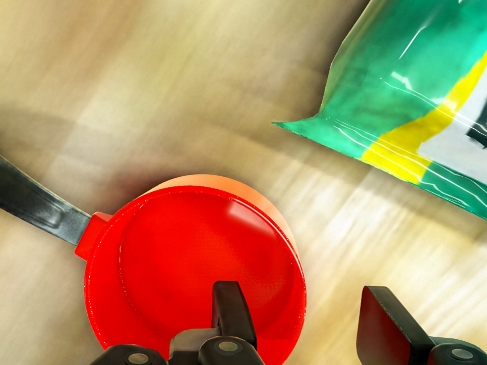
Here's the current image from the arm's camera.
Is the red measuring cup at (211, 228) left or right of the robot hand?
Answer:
Left
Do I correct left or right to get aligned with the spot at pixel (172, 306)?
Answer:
Left
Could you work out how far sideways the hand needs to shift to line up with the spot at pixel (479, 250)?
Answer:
3.5 in to the right
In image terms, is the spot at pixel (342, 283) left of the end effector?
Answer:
Nope
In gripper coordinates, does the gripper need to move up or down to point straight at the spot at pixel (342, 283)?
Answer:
Down
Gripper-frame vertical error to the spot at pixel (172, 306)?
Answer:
0.9 in down
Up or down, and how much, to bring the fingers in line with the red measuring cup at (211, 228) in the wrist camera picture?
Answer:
0.3 in up
